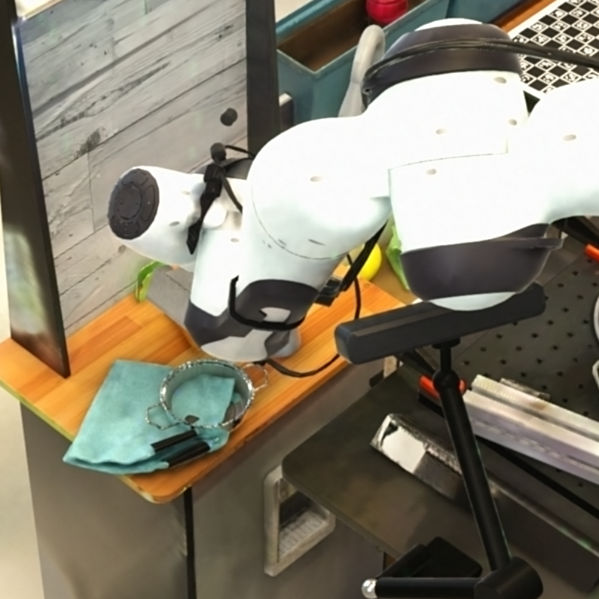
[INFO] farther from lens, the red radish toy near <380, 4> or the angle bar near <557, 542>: red radish toy
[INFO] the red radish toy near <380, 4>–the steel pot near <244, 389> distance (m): 0.56
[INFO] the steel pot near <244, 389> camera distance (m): 2.15
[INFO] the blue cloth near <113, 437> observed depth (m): 2.10
